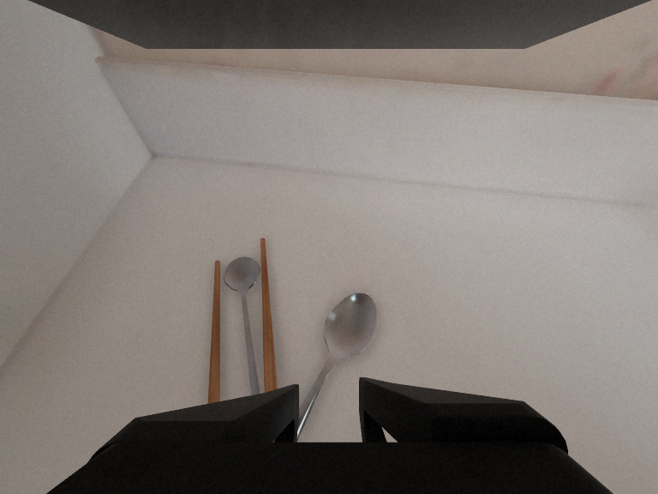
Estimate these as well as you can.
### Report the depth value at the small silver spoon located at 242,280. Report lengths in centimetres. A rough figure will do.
25

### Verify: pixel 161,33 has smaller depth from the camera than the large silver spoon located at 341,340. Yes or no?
Yes.

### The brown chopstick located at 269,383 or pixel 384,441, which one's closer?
pixel 384,441

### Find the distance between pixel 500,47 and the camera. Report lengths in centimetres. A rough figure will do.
3

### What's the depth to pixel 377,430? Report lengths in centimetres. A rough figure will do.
10

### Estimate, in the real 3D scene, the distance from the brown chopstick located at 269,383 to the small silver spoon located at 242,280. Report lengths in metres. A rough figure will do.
0.09

